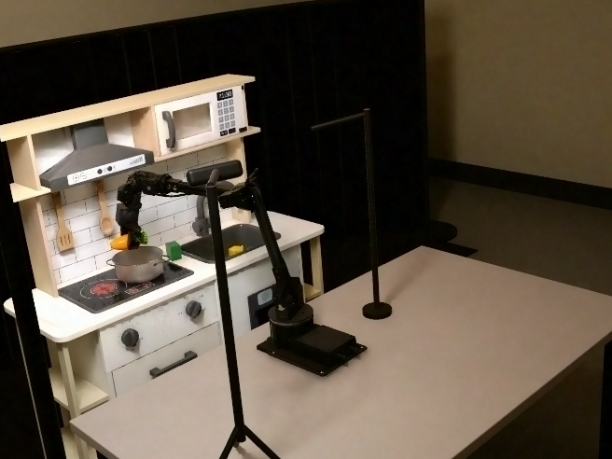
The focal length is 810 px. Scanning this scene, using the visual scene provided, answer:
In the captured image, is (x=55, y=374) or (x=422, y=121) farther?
(x=422, y=121)

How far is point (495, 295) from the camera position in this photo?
1966mm

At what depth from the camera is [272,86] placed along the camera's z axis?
3.231m

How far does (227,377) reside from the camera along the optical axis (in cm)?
169.6

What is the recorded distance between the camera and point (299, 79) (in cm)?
327.8

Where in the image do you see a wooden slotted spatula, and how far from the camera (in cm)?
(66, 242), 190.4 cm

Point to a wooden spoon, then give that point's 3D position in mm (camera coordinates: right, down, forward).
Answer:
(105, 217), at (-489, -29, 1966)

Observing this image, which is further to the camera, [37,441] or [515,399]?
[37,441]

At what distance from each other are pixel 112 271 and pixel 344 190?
169.7 centimetres

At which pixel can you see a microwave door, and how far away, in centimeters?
[171,117], 192.6 centimeters

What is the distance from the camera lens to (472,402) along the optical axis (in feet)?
5.065

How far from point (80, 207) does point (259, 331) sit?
0.527 meters

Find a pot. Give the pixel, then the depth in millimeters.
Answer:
(130,267), 1867 millimeters

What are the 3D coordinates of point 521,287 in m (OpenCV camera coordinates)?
(0.528, 0.143, 1.994)

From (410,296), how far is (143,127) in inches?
30.47

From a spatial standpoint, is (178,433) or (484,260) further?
(484,260)

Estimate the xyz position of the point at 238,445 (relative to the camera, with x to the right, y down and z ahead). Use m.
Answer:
(-0.122, 0.388, 1.456)

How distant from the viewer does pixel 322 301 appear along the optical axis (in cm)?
200.3

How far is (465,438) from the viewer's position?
1441 mm

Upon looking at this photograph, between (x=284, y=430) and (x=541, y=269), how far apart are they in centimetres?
190.6

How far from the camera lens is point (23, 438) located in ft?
7.564
